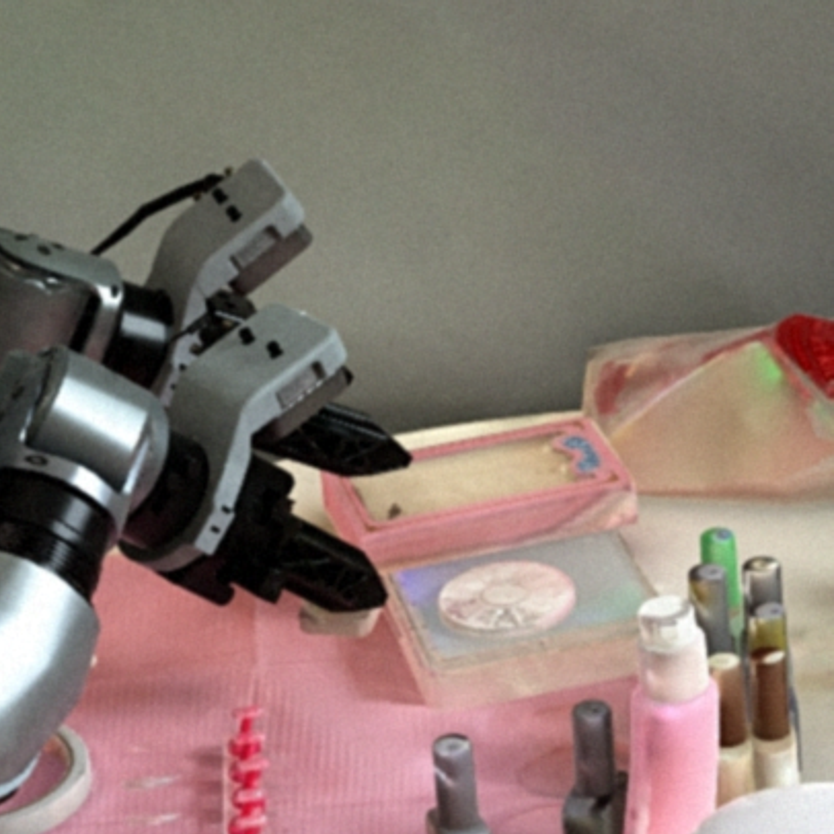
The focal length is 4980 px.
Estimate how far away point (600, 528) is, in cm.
217.4
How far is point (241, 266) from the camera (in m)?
2.122
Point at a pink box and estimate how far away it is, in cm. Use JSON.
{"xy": [557, 481], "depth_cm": 218.0}
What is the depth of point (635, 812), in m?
1.956
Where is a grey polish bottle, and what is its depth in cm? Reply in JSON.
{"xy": [604, 828], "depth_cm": 195.7}
